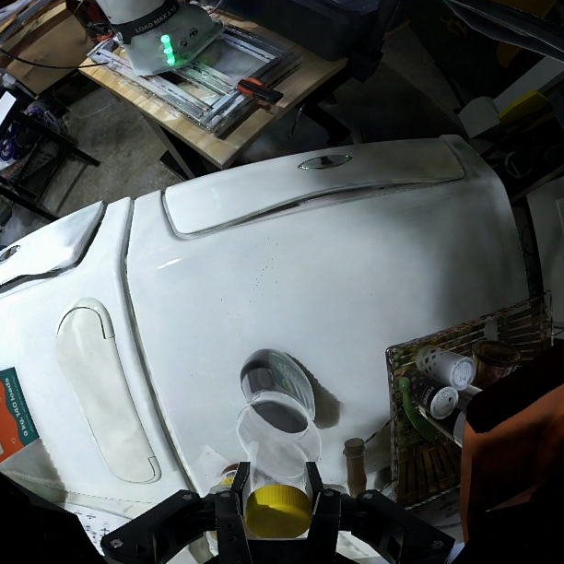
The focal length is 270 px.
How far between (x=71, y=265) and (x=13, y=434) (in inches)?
13.60

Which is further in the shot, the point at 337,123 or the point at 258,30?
the point at 337,123

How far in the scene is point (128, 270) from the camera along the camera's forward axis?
351mm

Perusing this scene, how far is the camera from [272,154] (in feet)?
4.18

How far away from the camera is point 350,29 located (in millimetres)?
340

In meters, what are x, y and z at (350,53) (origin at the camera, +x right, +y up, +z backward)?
(0.150, 0.493, -0.433)

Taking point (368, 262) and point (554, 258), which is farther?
point (554, 258)

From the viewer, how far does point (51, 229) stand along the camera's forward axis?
0.40 meters

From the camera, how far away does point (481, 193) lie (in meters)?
0.37

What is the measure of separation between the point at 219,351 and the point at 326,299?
0.16 meters

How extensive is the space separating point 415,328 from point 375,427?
0.16m

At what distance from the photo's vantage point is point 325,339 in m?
0.36

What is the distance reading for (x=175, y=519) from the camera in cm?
8.2

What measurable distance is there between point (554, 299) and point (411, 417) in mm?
1623

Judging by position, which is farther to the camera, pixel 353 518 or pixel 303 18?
pixel 303 18

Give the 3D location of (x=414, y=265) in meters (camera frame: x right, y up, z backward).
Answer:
(0.193, 0.023, -0.366)

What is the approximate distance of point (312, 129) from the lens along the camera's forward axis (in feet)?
4.22

